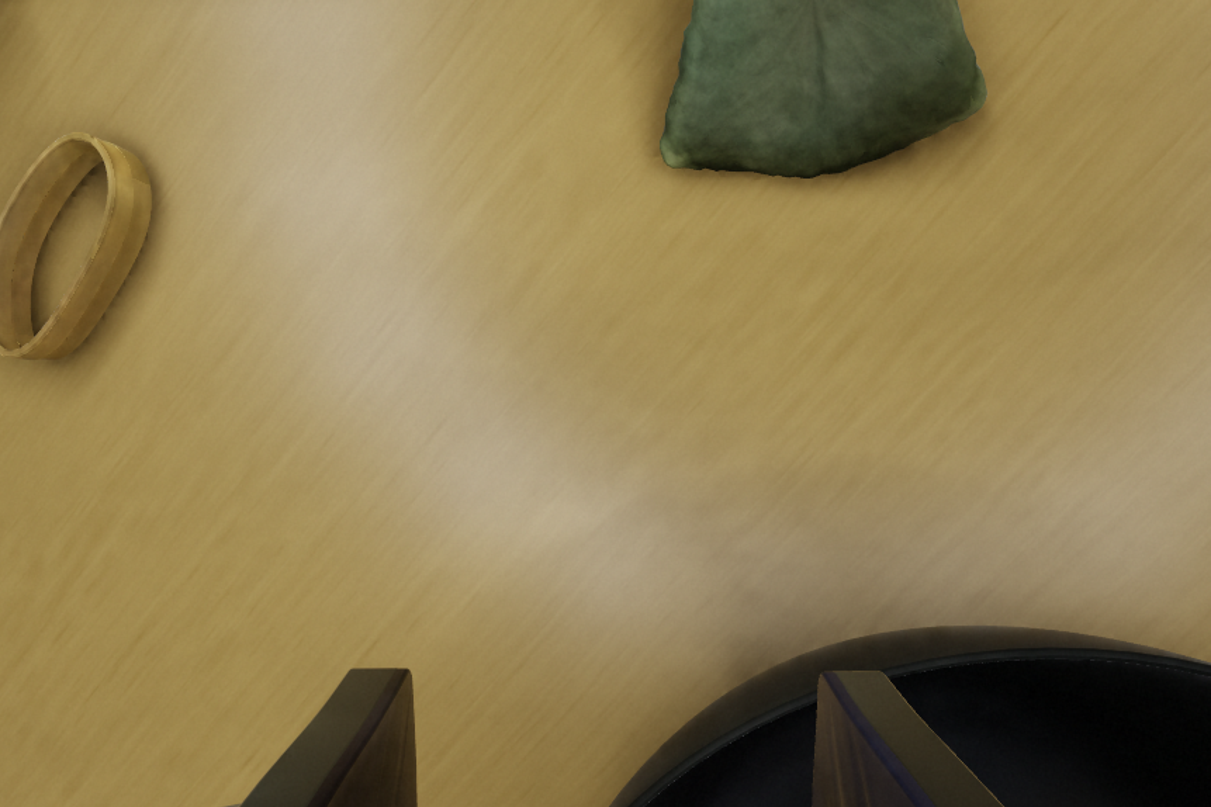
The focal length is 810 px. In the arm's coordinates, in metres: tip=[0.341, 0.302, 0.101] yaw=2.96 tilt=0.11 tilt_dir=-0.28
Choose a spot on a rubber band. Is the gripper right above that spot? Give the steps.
Rubber band: at (11, 310)
Spot straight below the gripper: (644, 553)
Offset right in the picture ≈ -0.152 m
Offset up in the picture ≈ 0.057 m
Picture right, in the arm's axes = (cos(yaw), sin(yaw)) = (cos(2.96), sin(2.96)) = (-0.984, 0.181)
Picture up, in the arm's axes = (-sin(yaw), cos(yaw)) = (-0.181, -0.984)
Move = offset right * picture right + offset up * picture up = -0.152 * (-0.984, 0.181) + 0.057 * (-0.181, -0.984) = (0.139, -0.084) m
New position = tip + move = (0.341, 0.302) + (0.139, -0.084) = (0.480, 0.218) m
Distance to move = sqrt(0.139^2 + (-0.084)^2) = 0.162 m
Lined up (within 0.02 m)? 0.162 >= 0.02, so no
